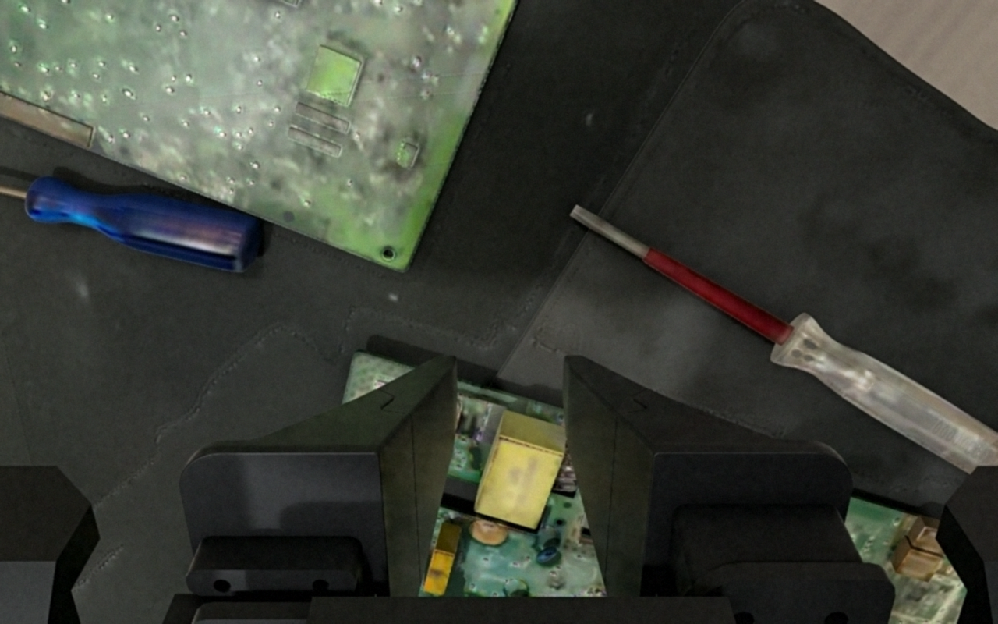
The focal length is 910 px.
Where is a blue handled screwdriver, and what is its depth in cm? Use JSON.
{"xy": [113, 218], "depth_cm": 24.5}
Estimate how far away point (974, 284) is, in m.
0.235
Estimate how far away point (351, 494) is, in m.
0.131
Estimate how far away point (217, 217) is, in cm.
24.5
